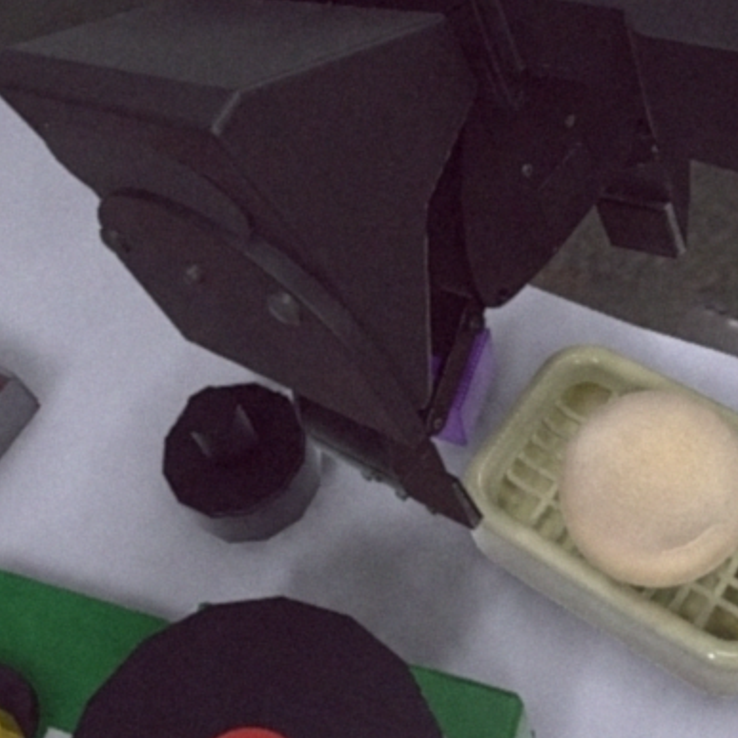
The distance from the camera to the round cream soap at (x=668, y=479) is three hundred sixty-one millimetres.
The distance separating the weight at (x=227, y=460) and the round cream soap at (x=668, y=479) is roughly one hundred sixty-one millimetres.
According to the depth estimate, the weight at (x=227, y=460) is four hundred seventeen millimetres from the camera.
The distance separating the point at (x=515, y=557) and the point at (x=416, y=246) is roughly two hundred six millimetres.
